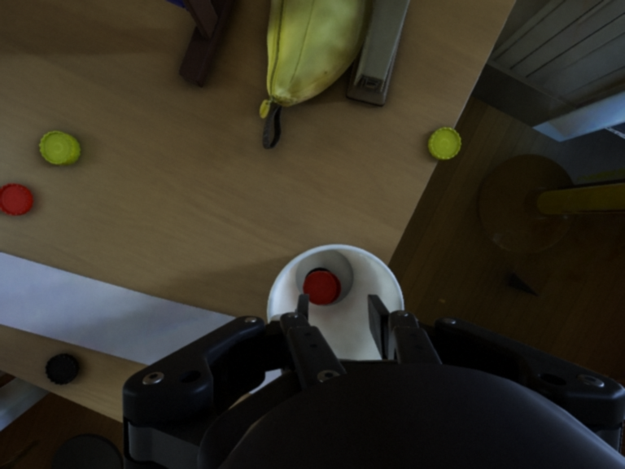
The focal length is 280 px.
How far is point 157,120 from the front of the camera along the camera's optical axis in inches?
11.34

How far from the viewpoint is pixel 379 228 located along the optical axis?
11.74 inches

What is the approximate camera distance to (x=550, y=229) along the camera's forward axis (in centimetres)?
99.2

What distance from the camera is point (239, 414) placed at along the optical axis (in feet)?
0.23

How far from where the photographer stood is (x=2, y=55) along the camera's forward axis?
28.2 cm

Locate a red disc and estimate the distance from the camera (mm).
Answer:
[10,200], 286 mm

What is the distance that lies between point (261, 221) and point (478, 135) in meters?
1.04

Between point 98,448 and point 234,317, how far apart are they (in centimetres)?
125.5

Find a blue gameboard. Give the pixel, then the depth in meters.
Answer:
[206, 33], 0.260 meters

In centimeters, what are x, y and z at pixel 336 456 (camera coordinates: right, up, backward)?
(0.2, -2.3, -2.9)

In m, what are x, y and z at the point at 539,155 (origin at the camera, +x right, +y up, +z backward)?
(0.805, 0.279, -1.006)

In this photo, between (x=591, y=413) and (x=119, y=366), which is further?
(x=119, y=366)

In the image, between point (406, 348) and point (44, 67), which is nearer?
point (406, 348)

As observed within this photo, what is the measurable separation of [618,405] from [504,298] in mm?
1201

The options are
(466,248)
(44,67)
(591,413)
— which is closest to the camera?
(591,413)

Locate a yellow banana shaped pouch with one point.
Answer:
(303,27)

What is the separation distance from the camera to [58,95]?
0.28 metres

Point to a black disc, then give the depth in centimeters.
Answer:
(57, 373), 29.7 centimeters

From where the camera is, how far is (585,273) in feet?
3.50

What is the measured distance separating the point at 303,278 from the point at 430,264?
88.6cm

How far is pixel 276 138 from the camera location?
0.877ft
